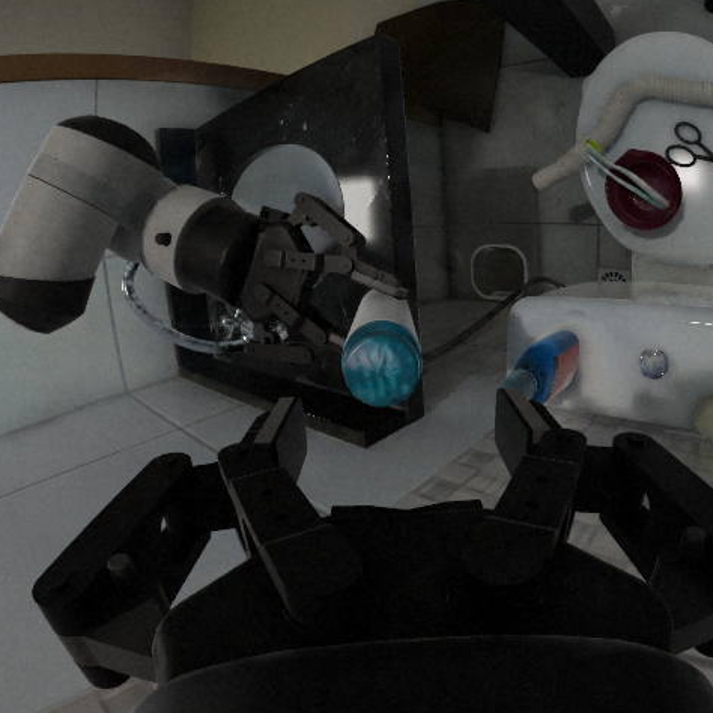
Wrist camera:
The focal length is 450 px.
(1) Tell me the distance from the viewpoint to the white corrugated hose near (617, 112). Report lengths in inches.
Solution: ~23.6 inches
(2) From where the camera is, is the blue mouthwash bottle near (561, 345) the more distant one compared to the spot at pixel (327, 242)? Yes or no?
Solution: No
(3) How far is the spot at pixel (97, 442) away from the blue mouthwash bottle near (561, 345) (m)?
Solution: ~0.616 metres
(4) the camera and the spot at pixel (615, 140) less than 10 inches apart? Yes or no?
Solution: No
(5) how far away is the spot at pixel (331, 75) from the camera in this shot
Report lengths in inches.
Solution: ~19.9 inches
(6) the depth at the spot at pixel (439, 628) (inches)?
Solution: ~2.2 inches
